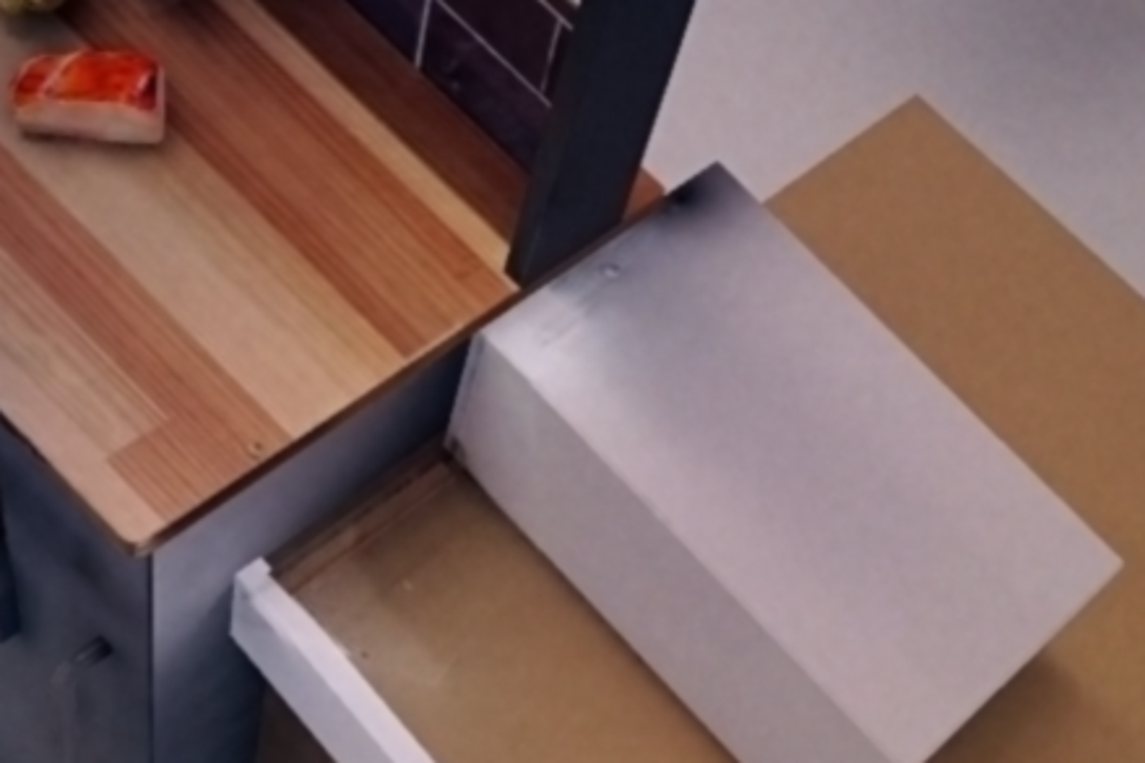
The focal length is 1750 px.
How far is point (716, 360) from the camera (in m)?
0.783
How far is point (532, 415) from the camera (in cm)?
76.4
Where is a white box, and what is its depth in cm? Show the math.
Pixel: (844, 600)
Edges: (557, 277), (977, 710)
Apparent size = √((977 - 557)² + (710 - 277)²) = 603 px
True size ≈ 26.5 cm
Depth = focal length · true size / apparent size = 1750 · 26.5 / 603 = 76.9 cm
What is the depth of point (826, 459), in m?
0.775
